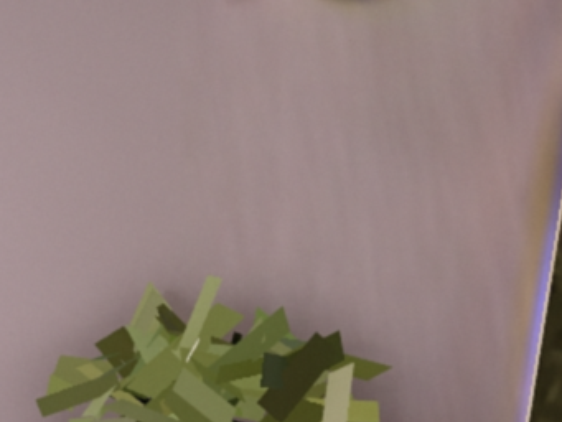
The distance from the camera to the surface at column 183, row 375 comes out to 12.5 centimeters.
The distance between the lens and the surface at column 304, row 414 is 13.1 centimeters.
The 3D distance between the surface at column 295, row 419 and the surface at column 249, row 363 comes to 1.0 centimeters.
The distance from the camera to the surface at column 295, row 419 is 13.0 centimeters.
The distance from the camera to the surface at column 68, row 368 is 14.1 centimeters.
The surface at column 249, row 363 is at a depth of 12.9 centimeters.
